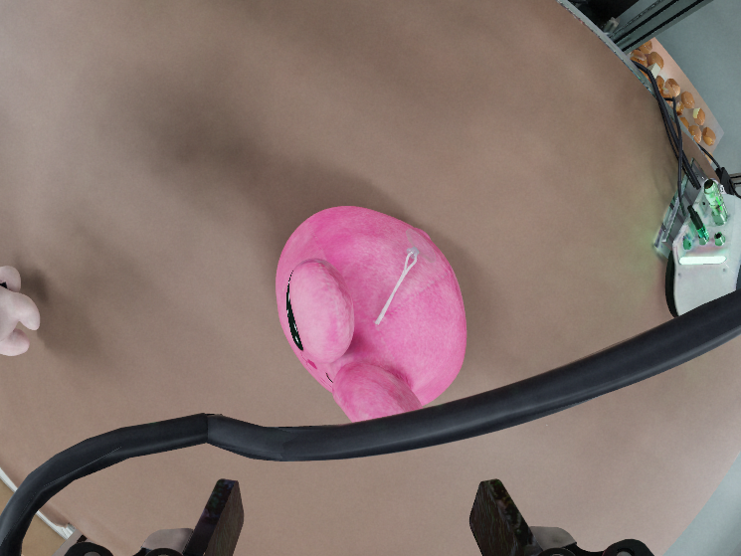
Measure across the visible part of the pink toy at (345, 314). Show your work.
True span ≈ 14.0 cm
Endpoints: (282, 328), (460, 290)
Apparent span = √((460 − 282)² + (328 − 290)²) = 182 px
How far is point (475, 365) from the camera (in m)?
0.37
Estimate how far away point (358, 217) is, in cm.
28.5
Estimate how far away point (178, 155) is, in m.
0.37
